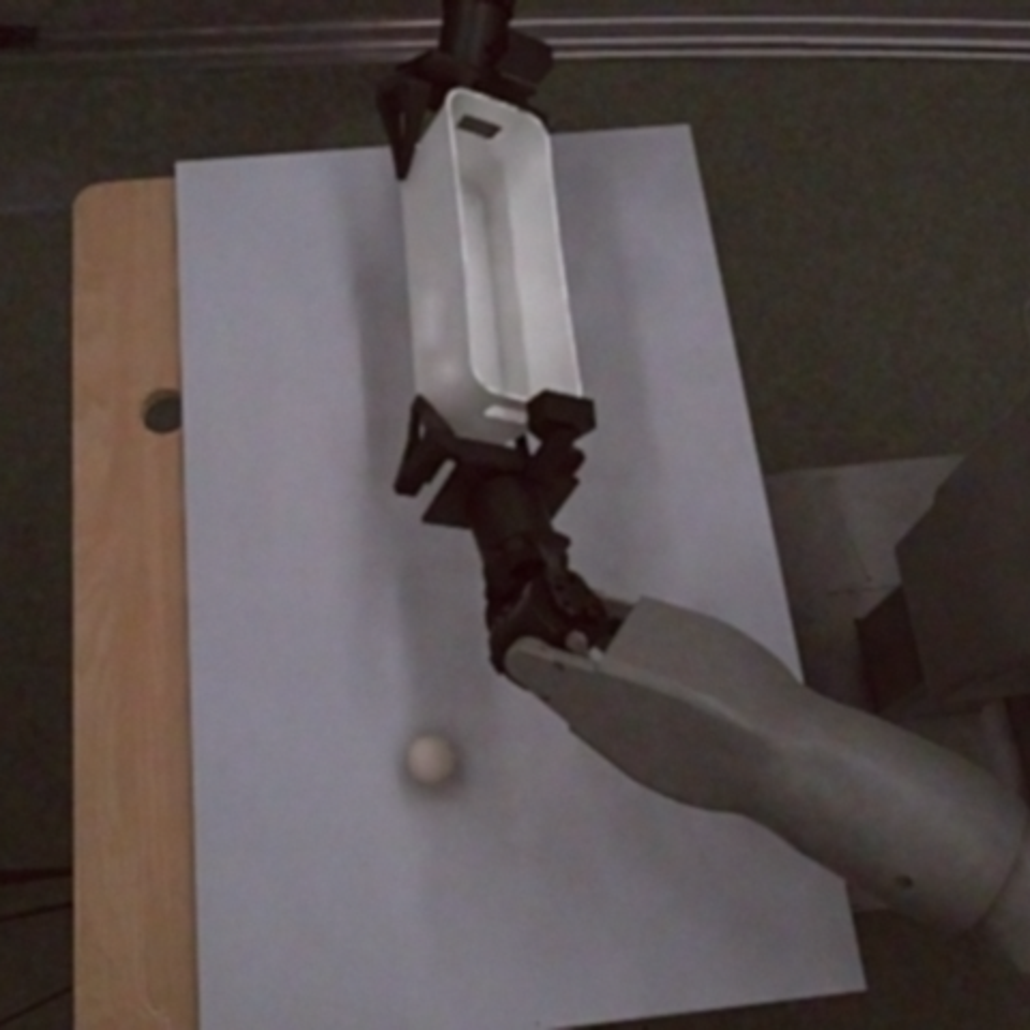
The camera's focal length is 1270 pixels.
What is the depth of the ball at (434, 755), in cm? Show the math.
Physical size ≈ 3.9 cm
Opposite edges: (412, 778), (448, 742)
Size in the image = √((448 - 412)² + (778 - 742)²) = 51 px
Distance = focal length × physical size / size in the image = 1270 × 3.9 / 51 = 97.1 cm
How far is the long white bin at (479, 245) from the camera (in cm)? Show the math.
Physical size ≈ 12.4 cm
Opposite edges: (407, 275), (562, 255)
Size in the image = √((562 - 407)² + (275 - 255)²) = 156 px
Distance = focal length × physical size / size in the image = 1270 × 12.4 / 156 = 100.9 cm
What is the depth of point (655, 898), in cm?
98.5
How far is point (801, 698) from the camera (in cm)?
81.4
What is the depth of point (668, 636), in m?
0.827
